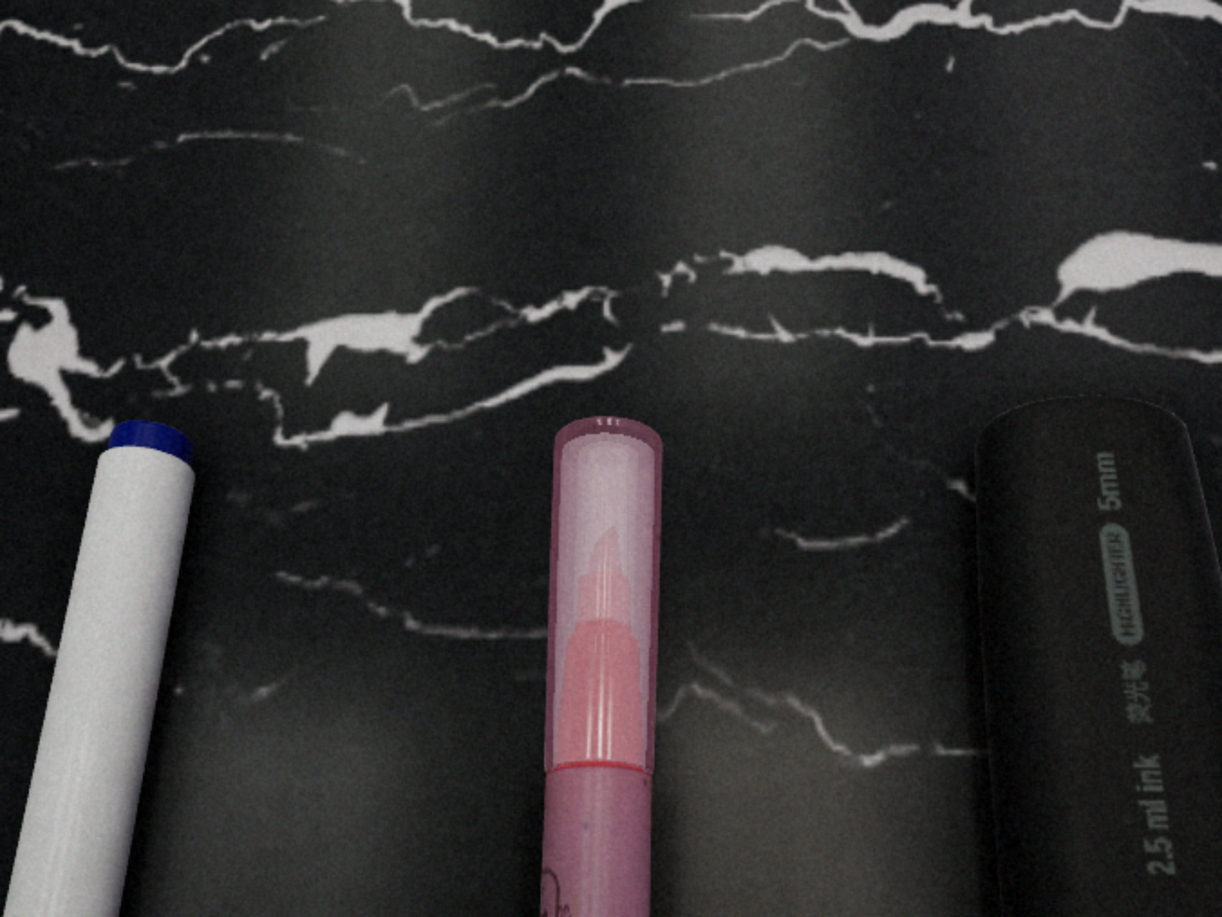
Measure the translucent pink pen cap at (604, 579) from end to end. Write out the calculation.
Physical size ≈ 3.9 cm
Edges: (599, 761), (609, 416)
Size in pixels = √((609 - 599)² + (761 - 416)²) = 345 px
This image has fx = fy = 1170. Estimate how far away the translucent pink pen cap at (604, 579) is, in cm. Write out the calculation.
Depth = focal length × physical size / size in pixels = 1170 × 3.9 / 345 = 13.2 cm
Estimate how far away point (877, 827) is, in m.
0.13
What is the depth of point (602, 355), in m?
0.15
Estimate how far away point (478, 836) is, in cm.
12.8
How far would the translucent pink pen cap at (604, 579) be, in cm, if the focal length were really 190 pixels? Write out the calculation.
Depth = focal length × physical size / size in pixels = 190 × 3.9 / 345 = 2.1 cm
